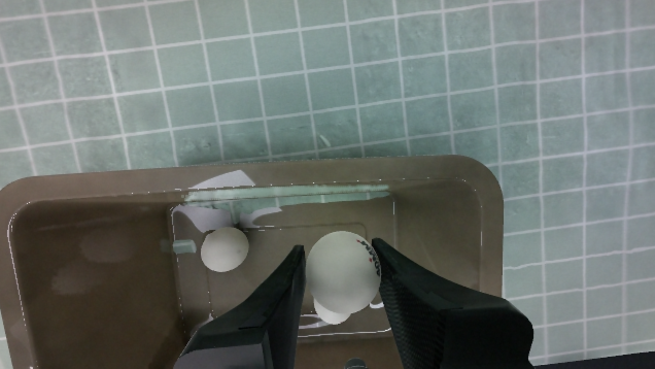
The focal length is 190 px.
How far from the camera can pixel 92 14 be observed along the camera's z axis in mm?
182

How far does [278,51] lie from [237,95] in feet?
0.198

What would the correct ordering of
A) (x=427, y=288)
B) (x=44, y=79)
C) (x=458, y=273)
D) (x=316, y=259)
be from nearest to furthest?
(x=427, y=288) → (x=316, y=259) → (x=458, y=273) → (x=44, y=79)

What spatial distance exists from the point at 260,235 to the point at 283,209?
0.037 meters

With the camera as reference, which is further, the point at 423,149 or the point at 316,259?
the point at 423,149

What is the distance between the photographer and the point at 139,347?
171 mm

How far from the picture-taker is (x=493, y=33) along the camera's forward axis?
191 millimetres

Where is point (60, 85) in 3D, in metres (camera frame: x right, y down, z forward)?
(-0.262, -0.098, 0.187)

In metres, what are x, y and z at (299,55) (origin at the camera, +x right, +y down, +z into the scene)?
(-0.028, -0.130, 0.191)

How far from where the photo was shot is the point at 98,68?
18.8 cm

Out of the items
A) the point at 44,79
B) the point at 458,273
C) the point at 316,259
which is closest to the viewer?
the point at 316,259

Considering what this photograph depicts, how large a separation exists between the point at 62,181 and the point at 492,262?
258 millimetres

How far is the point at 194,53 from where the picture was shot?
0.188m

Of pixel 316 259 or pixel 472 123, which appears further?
pixel 472 123

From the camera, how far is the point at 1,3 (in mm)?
179

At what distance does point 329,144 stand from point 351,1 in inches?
5.55

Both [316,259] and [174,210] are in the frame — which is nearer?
[316,259]

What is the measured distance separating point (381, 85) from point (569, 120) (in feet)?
0.669

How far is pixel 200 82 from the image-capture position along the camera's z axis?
19.1 centimetres

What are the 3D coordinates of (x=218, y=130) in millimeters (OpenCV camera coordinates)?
(-112, -56, 195)

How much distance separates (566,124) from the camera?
20.2cm

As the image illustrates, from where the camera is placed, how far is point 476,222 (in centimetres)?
12.0

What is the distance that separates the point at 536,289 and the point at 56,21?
573mm
